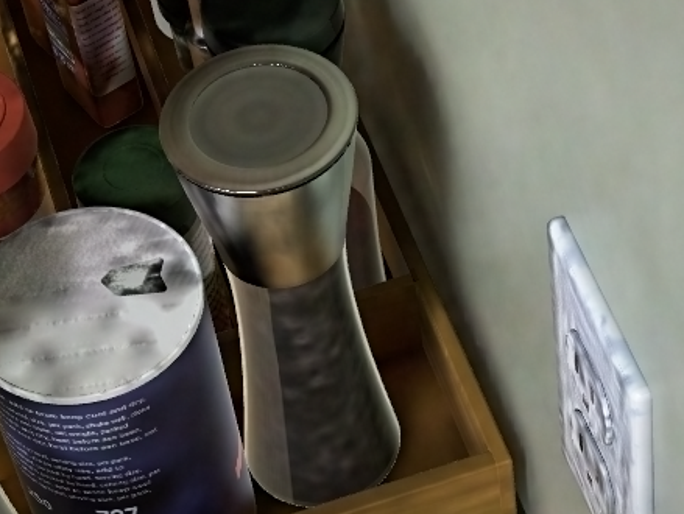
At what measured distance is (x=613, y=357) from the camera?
638 millimetres

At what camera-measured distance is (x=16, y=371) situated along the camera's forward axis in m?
0.792

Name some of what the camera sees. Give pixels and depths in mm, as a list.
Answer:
- pepper grinder (223, 131): 780 mm

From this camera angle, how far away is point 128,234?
82.5 cm

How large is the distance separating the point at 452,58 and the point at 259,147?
6.9cm

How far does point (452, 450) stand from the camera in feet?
3.020

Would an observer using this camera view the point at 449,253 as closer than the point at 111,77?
Yes

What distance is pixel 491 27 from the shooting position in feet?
2.270

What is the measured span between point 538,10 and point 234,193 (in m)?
0.170

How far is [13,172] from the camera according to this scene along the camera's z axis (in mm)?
904

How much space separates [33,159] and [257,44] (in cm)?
13.3

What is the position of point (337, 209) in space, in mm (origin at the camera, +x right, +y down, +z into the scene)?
(-2, -16, 794)

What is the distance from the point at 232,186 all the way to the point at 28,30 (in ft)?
1.174

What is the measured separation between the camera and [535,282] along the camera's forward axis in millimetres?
747

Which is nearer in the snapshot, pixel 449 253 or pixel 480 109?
pixel 480 109

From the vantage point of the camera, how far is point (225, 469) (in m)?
0.859

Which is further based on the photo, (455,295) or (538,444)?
(455,295)

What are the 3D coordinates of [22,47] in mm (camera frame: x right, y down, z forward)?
(-147, -96, 1087)
